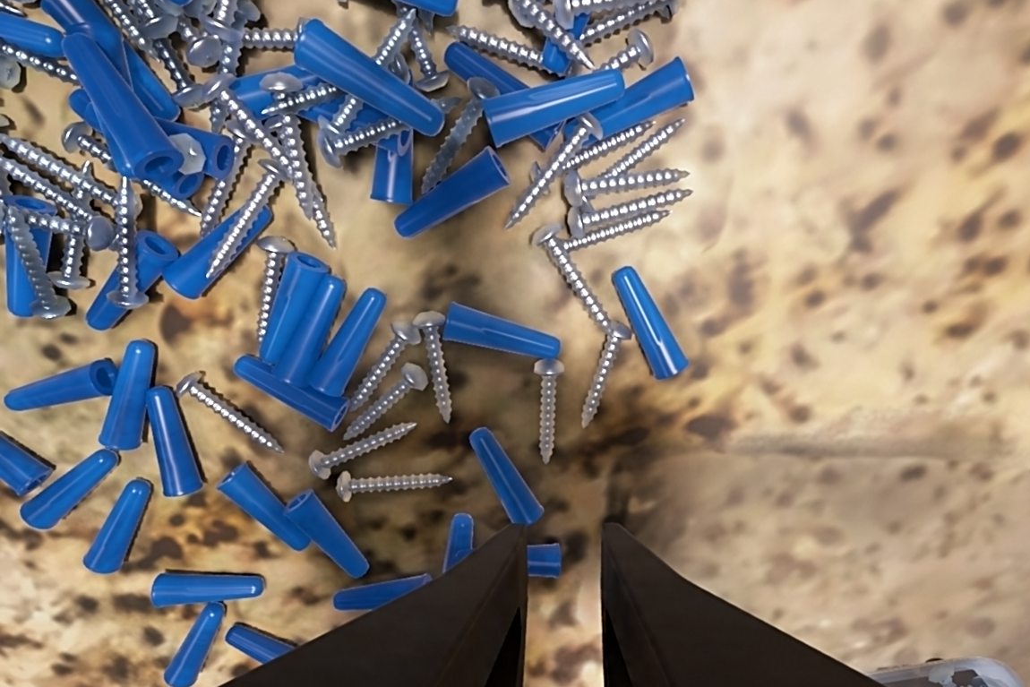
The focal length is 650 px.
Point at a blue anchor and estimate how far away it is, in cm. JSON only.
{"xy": [295, 304], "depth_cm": 15.1}
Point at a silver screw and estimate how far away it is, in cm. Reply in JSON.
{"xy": [540, 368], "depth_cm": 15.8}
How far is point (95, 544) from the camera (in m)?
0.174
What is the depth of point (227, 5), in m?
0.124
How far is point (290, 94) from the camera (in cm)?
12.7
